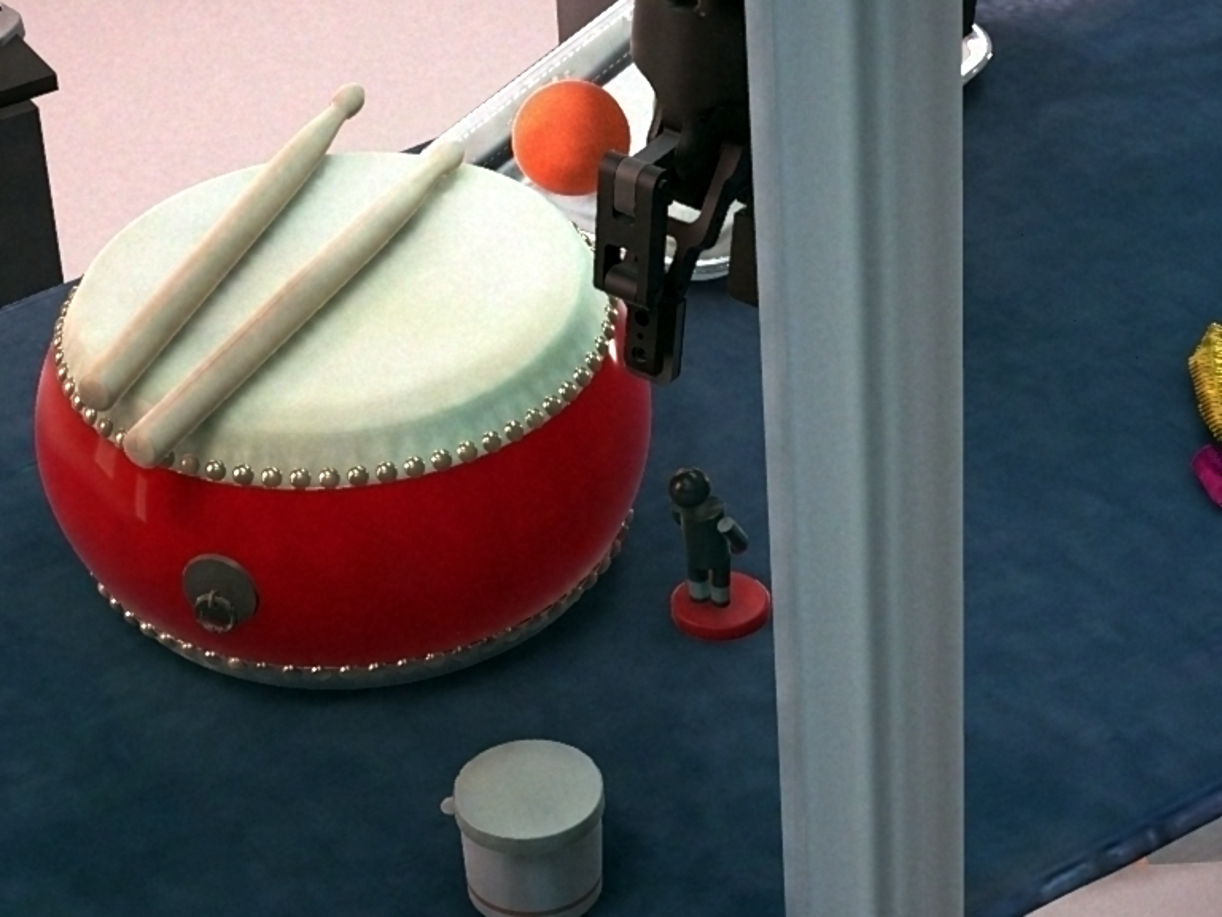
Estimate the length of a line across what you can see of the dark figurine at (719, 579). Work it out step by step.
Real size ≈ 5.8 cm
Edge pixels: (717, 498), (721, 641)
Size in pixels = √((721 − 717)² + (641 − 498)²) = 143 px
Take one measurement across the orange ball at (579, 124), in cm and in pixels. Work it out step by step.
Real size ≈ 5.3 cm
Edge pixels: (531, 179), (608, 92)
Size in pixels = √((608 − 531)² + (179 − 92)²) = 116 px
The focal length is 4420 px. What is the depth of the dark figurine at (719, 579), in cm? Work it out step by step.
Distance from the camera = focal length × real size ÷ size in pixels = 4420 × 5.8 ÷ 143 = 179.3 cm
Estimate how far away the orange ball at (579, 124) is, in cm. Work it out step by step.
Distance from the camera = focal length × real size ÷ size in pixels = 4420 × 5.3 ÷ 116 = 201.9 cm
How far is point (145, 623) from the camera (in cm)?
175.5
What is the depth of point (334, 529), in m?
1.68
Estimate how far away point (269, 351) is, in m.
1.71
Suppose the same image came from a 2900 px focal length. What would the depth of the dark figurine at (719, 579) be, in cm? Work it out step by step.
Distance from the camera = focal length × real size ÷ size in pixels = 2900 × 5.8 ÷ 143 = 117.6 cm
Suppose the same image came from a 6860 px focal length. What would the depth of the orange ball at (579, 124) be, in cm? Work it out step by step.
Distance from the camera = focal length × real size ÷ size in pixels = 6860 × 5.3 ÷ 116 = 313.4 cm
